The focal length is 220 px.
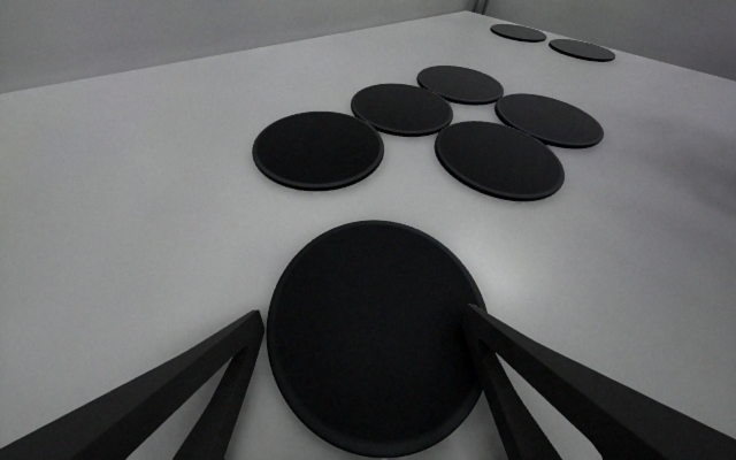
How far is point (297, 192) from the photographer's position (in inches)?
6.47

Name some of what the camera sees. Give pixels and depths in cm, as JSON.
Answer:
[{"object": "black coaster", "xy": [492, 174], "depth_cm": 18.3}]

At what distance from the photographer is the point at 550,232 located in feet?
0.510

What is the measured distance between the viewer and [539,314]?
121 mm

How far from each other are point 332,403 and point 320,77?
33.3 centimetres

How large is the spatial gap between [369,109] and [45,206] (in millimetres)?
255

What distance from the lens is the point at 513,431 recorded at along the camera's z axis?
0.075m

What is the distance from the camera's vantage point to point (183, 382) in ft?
0.203

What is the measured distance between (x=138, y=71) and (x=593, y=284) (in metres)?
0.484

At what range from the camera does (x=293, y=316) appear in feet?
0.357

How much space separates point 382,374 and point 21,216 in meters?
0.237

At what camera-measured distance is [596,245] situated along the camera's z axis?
15.1 centimetres

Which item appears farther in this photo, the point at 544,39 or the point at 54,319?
the point at 544,39

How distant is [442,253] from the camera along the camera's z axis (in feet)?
0.443

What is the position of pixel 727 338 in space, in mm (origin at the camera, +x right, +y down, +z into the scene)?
(193, 58, 119)

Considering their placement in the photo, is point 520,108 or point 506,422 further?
point 520,108

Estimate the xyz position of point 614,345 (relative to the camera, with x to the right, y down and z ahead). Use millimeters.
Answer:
(126, 59, 114)

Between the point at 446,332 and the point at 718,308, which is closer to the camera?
the point at 446,332
